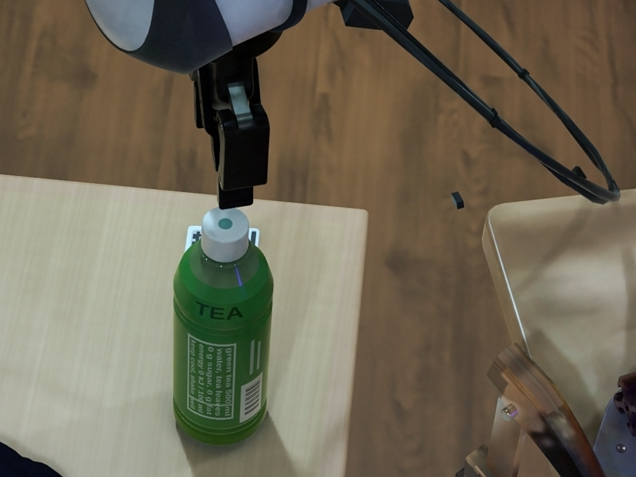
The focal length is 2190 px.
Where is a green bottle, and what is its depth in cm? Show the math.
Location: (238, 297)
Endpoints: (173, 339), (270, 343)
Size in the image = √((270 − 173)² + (343 − 339)²) = 97 px
Physical size ≈ 6.4 cm
Depth = focal length × physical size ÷ size in the image = 2190 × 6.4 ÷ 97 = 144.5 cm
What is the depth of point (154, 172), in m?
2.259
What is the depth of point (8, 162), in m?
2.260
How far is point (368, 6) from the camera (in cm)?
107.0
